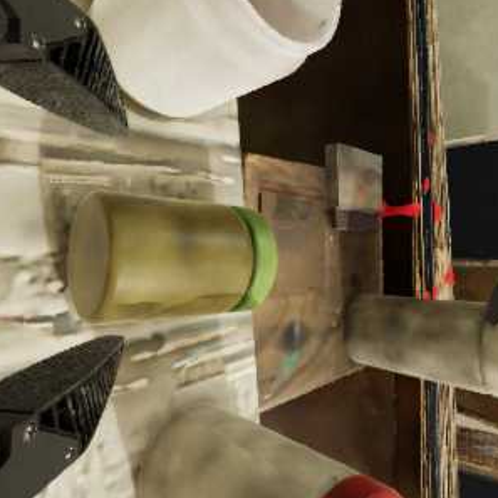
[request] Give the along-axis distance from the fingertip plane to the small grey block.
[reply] 329 millimeters
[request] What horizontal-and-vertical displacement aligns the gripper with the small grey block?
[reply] right: 141 millimeters / up: 57 millimeters
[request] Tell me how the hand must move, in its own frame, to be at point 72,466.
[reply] left: 66 millimeters / down: 153 millimeters / forward: 51 millimeters
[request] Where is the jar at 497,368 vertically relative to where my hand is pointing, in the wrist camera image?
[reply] down: 137 millimeters
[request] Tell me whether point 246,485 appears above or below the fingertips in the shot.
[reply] below
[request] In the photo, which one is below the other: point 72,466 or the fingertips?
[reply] point 72,466
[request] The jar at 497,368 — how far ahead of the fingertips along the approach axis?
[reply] 223 millimeters
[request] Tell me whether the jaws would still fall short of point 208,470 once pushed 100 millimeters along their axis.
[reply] no
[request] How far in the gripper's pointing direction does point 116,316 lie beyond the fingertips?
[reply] 17 millimeters
